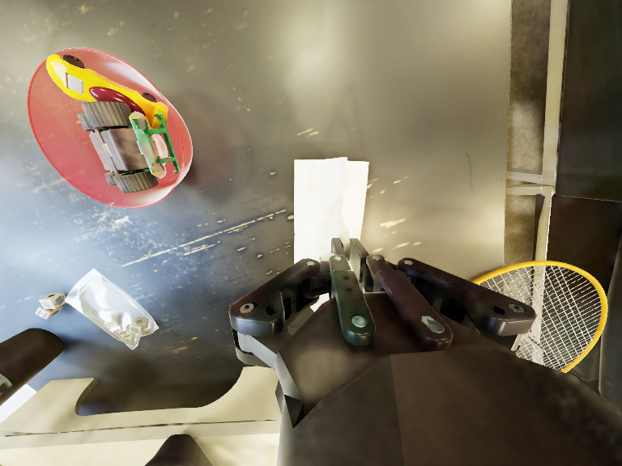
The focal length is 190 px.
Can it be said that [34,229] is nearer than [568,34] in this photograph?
Yes

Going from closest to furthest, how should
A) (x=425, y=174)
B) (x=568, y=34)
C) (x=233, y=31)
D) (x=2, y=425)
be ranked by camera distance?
(x=233, y=31), (x=425, y=174), (x=2, y=425), (x=568, y=34)

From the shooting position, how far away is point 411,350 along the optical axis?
0.065 m

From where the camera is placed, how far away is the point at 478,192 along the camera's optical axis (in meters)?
0.227

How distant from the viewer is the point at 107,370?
32.6 cm

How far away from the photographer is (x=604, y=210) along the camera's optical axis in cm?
40.6

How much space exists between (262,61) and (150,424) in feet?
1.520

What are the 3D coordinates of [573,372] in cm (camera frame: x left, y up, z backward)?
(-82.2, -43.8, -60.4)

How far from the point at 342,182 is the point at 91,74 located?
20.8cm

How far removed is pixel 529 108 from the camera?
548 mm

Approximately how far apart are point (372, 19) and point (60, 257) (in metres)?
0.450

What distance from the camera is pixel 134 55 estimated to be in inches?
7.09

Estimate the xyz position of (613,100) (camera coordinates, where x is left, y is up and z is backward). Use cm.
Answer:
(-53.6, 23.5, -34.2)

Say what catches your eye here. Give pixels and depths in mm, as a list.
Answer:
- small clear bag (117, 317): 267 mm
- orange badminton racket (546, 263): 255 mm
- toy car (111, 132): 147 mm

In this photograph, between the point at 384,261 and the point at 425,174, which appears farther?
the point at 425,174

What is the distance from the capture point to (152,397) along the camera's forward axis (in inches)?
13.84

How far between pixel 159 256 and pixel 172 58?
0.218 meters

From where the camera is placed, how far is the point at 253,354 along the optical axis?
8.1 centimetres
